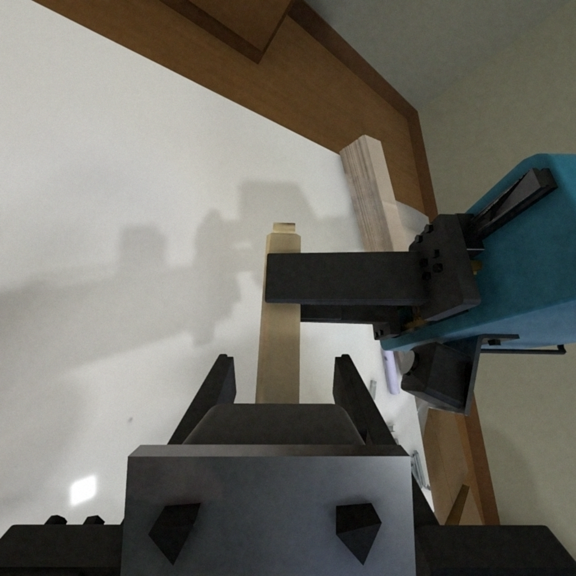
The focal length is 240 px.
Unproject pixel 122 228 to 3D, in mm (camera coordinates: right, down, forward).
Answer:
(-132, -48, 190)

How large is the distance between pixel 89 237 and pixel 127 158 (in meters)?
0.076

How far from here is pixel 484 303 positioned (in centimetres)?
9.0

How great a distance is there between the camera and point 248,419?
34 mm

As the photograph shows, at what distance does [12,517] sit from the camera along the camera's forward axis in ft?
0.442

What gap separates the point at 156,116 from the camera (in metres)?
0.222

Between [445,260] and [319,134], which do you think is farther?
[319,134]

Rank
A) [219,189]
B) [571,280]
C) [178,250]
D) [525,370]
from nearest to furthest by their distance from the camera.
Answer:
[571,280] → [178,250] → [219,189] → [525,370]

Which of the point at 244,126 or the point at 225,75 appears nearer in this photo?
the point at 244,126

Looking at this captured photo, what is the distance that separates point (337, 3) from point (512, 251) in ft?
5.559

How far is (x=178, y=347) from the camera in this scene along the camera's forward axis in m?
0.201

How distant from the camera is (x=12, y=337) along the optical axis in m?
0.146

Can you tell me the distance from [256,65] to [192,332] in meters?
1.187

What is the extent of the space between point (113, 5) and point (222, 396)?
3.560ft

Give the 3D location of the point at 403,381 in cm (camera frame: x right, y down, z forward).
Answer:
(5.8, 4.7, 12.0)

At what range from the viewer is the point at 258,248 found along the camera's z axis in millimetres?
267

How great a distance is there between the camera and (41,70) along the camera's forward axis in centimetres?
17.6
